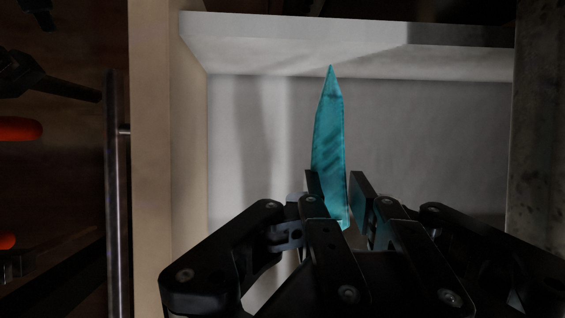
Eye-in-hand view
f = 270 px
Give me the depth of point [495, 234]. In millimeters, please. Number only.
101
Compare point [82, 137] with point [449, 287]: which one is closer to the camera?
point [449, 287]
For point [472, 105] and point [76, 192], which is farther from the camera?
point [76, 192]
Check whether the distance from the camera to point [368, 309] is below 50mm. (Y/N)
N
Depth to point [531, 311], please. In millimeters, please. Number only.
80
